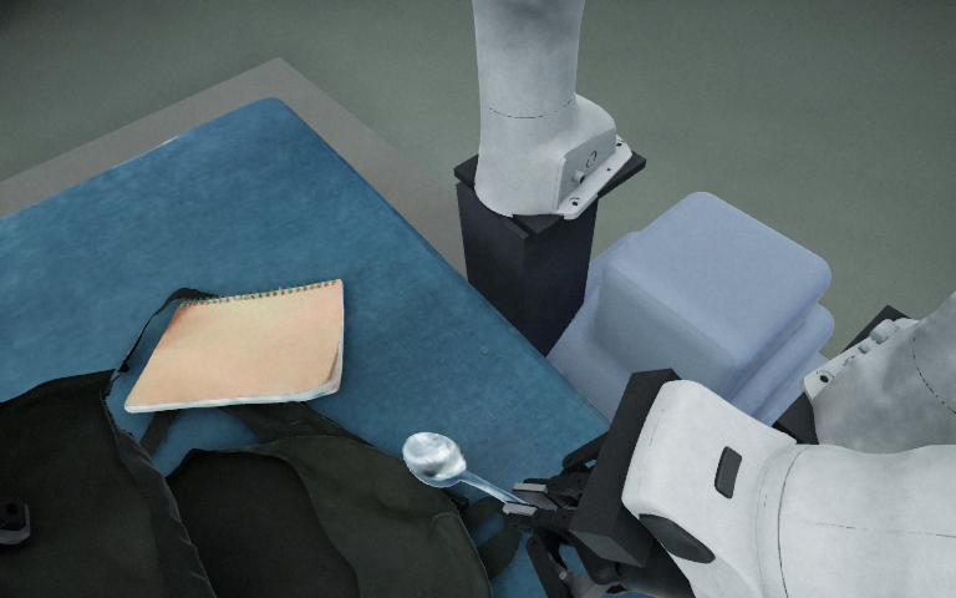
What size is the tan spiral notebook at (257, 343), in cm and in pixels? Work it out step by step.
True size ≈ 21.0 cm
Edges: (154, 351), (343, 337)
Apparent size = √((343 - 154)² + (351 - 337)²) = 190 px
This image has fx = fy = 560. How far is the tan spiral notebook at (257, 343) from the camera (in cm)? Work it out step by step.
Depth = focal length · true size / apparent size = 560 · 21.0 / 190 = 61.9 cm
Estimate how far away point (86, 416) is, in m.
0.377
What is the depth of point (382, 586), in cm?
46.2
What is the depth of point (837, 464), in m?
0.232
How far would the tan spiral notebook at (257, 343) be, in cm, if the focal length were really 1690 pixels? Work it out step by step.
Depth = focal length · true size / apparent size = 1690 · 21.0 / 190 = 186.8 cm
